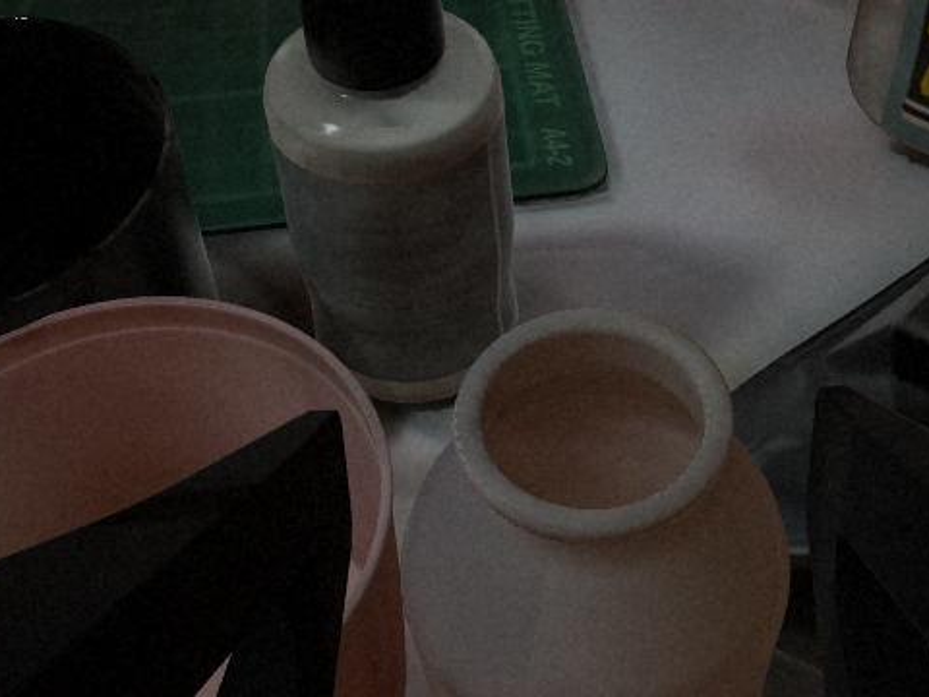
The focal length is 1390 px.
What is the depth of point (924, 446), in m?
0.10
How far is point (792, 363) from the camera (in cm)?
22.5
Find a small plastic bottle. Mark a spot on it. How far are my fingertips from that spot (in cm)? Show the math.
Where the fingertips would meet: at (576, 461), depth ≈ 12.6 cm
Small plastic bottle: at (587, 512), depth ≈ 11.9 cm
Ahead = object depth - fingertip depth = 11.9 - 12.6 = -0.7 cm
Right of the fingertips ≈ 0.1 cm
Down from the fingertips ≈ 0.4 cm
Total distance = √(ahead² + right² + down²) = √((-0.7)² + 0.1² + 0.4²) = 0.8 cm
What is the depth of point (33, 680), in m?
0.06
